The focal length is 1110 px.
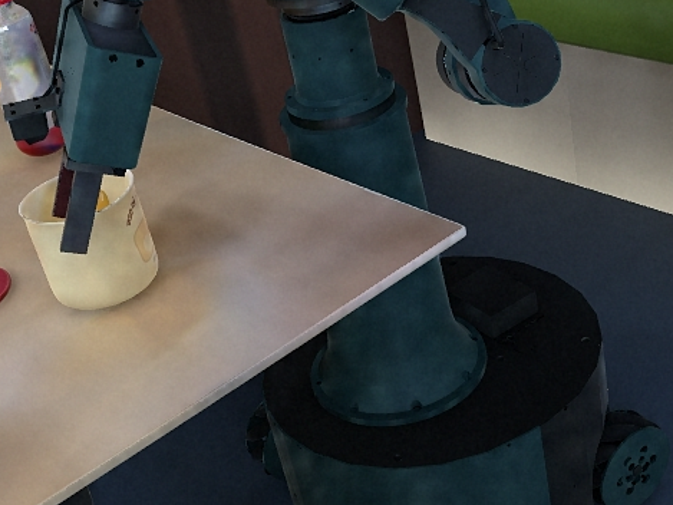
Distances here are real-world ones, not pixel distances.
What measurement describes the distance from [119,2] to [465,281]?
1.01m

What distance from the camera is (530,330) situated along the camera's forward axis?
1579mm

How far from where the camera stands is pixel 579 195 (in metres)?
2.38

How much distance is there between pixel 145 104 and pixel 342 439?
0.86 metres

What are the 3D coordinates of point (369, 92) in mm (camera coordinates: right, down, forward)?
(39, -189, 1313)

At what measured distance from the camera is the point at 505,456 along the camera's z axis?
4.596 ft

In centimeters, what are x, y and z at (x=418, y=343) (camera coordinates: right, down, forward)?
(10.7, 11.9, 145.4)

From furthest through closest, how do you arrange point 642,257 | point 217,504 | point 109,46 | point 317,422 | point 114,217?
point 642,257
point 217,504
point 317,422
point 114,217
point 109,46

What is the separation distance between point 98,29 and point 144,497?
1.28 meters

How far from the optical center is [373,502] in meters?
1.44

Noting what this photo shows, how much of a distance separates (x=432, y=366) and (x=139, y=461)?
0.68m

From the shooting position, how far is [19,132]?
0.73 m

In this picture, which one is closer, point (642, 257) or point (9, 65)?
point (9, 65)

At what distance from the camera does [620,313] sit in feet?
6.57

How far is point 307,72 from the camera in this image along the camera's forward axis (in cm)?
129.5

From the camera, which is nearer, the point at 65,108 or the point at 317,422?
the point at 65,108

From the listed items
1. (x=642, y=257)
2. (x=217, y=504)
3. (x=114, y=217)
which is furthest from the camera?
(x=642, y=257)

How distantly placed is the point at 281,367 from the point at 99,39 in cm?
99.5

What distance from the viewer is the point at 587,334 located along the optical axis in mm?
1545

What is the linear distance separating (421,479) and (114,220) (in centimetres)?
66.1

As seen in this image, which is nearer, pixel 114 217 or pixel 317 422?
pixel 114 217

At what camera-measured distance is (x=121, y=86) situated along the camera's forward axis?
0.67 m

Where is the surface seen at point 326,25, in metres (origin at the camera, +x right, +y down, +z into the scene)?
(-0.011, -0.258, 1.256)
